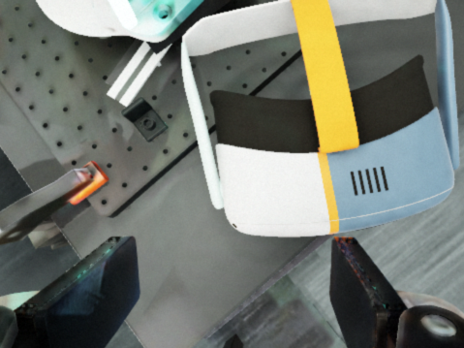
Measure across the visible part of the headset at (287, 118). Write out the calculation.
Actual span ≈ 19.1 cm
Edge pixels: (193, 124), (456, 108)
Span in the image = √((456 - 193)² + (124 - 108)²) = 263 px
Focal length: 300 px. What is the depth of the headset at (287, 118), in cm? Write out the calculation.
Depth = focal length · actual span / span in the image = 300 · 19.1 / 263 = 21.8 cm
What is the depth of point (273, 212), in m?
0.201
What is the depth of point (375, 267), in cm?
7.3
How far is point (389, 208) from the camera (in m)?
0.198
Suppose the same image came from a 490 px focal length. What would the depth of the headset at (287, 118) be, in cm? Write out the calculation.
Depth = focal length · actual span / span in the image = 490 · 19.1 / 263 = 35.6 cm
